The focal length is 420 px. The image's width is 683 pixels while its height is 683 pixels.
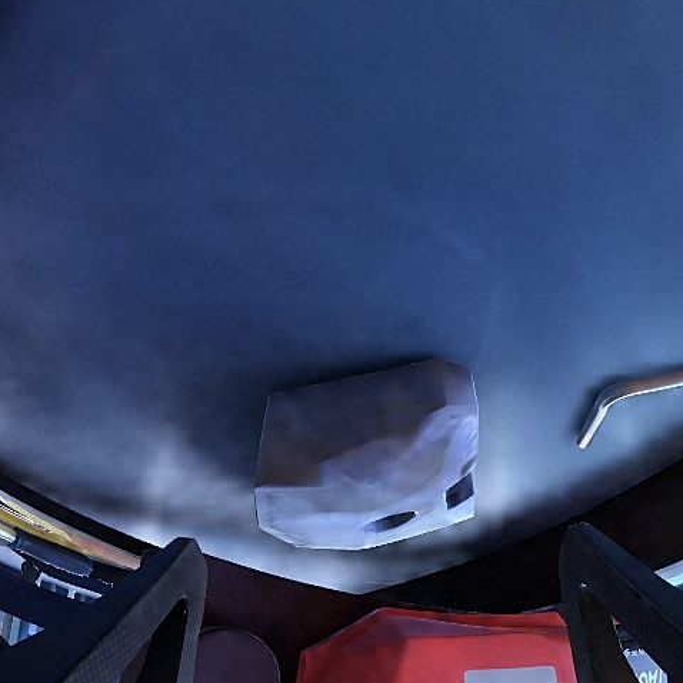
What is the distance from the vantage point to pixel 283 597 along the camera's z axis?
153 mm

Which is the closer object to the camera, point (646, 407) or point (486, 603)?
point (646, 407)

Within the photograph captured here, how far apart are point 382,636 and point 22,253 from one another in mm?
162

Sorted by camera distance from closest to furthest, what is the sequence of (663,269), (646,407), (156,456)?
(663,269), (646,407), (156,456)

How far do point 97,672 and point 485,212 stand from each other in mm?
97

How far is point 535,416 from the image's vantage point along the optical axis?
0.105m

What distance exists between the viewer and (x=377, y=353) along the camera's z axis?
0.087 m

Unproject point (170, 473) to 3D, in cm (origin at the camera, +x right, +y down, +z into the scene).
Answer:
(-6.4, 4.9, 14.4)

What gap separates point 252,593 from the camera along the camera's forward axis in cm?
15.0

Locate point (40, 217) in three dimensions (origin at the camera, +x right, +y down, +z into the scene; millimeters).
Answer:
(-57, -22, 63)

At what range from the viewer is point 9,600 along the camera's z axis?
35.2cm

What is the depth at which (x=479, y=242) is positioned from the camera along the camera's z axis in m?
0.065

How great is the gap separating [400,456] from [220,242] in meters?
0.052

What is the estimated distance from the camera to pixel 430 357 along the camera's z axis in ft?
0.287

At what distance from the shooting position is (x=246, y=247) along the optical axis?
0.068m

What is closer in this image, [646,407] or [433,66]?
[433,66]
